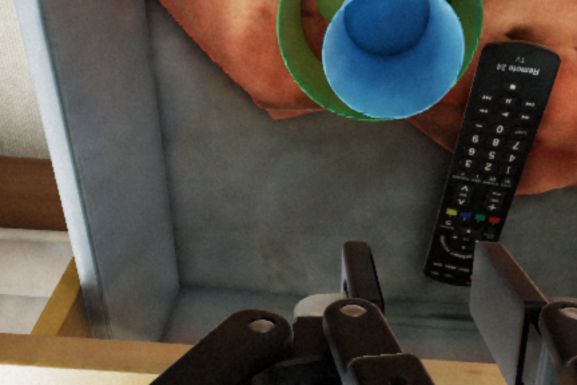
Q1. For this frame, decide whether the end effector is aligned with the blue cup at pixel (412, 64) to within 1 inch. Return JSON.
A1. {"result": false}

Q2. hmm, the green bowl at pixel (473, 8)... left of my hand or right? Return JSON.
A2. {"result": "right"}

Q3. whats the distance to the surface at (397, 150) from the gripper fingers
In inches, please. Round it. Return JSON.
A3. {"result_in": 12}

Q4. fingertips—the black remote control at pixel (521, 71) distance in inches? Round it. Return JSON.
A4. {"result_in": 11}

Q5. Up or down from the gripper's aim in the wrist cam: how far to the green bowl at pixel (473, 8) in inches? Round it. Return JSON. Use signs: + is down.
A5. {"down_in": -3}

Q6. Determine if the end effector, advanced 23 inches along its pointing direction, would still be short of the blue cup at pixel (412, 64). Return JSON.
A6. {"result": false}

